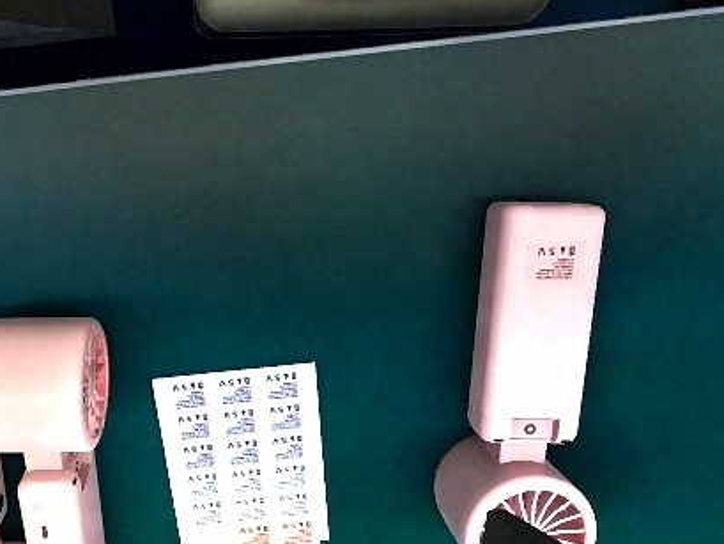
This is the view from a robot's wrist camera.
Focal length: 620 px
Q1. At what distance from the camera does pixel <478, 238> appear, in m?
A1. 0.311 m

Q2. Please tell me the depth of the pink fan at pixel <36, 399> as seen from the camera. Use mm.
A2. 233 mm

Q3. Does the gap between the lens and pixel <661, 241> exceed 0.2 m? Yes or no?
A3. Yes

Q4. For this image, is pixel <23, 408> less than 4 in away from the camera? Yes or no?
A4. No

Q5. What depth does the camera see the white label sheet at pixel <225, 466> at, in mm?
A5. 325 mm

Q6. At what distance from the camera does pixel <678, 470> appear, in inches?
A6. 14.9 in

